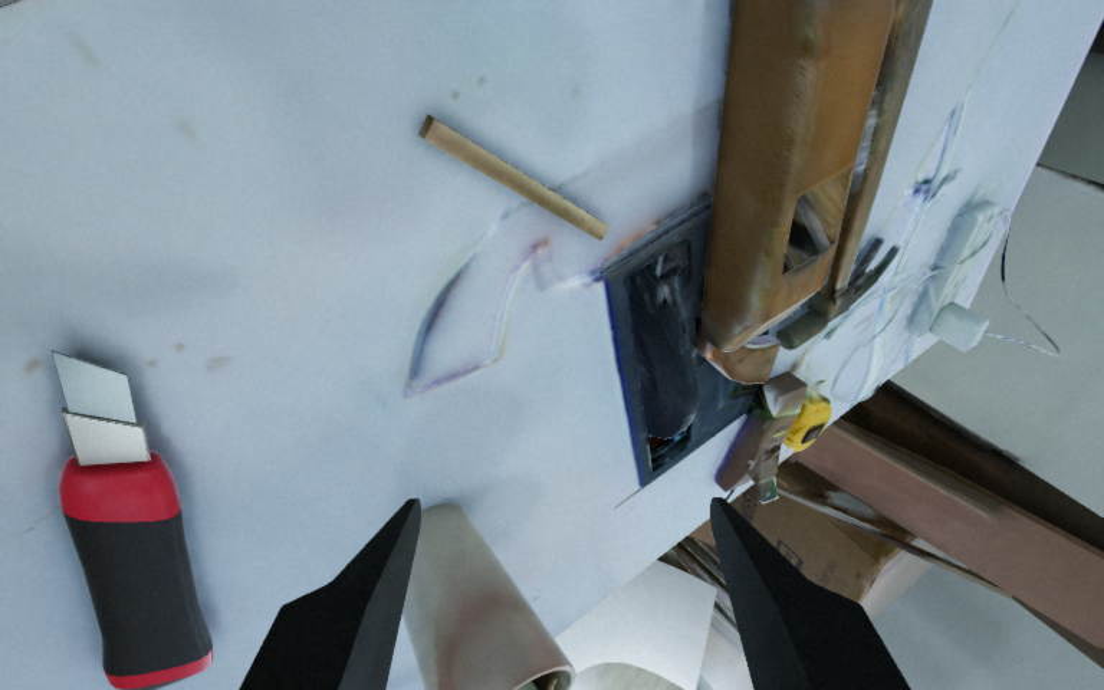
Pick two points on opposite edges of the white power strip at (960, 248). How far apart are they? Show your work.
True size ≈ 15.1 cm
Endpoints: (916, 337), (985, 199)
Size in the image = √((985 - 916)² + (337 - 199)²) = 154 px
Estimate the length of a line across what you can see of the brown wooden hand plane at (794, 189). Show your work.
True size ≈ 7.1 cm
Endpoints: (714, 180), (847, 195)
Size in the image = √((847 - 714)² + (195 - 180)²) = 134 px
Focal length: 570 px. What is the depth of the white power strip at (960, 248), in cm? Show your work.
Distance from the camera = focal length · true size / size in the image = 570 · 15.1 / 154 = 55.9 cm
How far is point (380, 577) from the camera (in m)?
0.089
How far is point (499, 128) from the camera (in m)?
0.236
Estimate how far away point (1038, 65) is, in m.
0.464
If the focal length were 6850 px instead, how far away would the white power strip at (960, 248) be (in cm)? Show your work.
Distance from the camera = focal length · true size / size in the image = 6850 · 15.1 / 154 = 671.7 cm
